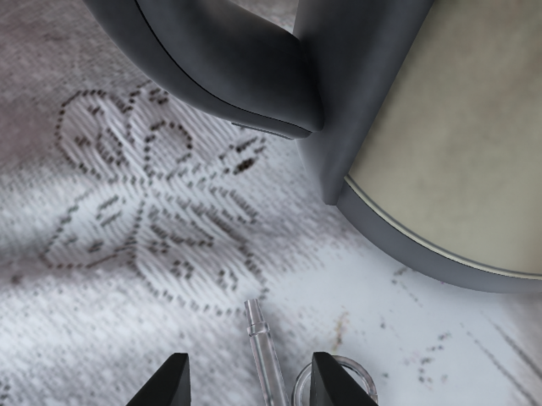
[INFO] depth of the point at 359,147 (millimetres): 162
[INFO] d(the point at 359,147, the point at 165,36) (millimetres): 73
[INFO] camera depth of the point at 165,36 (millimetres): 106
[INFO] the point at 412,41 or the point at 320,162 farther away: point at 320,162
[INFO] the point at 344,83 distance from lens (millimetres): 139
